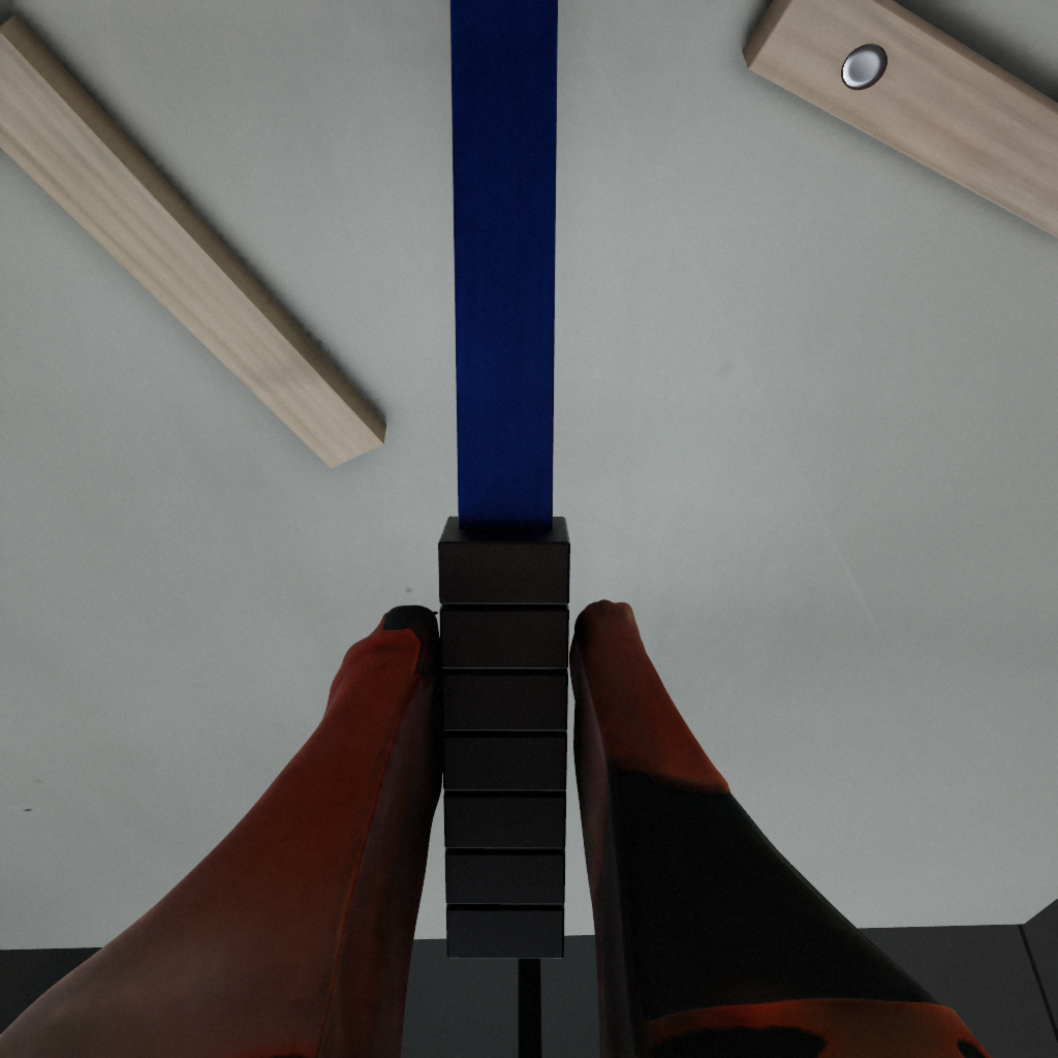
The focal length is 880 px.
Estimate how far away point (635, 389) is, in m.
0.213
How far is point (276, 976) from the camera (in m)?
0.064
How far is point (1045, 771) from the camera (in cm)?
38.7
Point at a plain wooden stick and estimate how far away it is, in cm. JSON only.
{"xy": [60, 111], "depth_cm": 15.3}
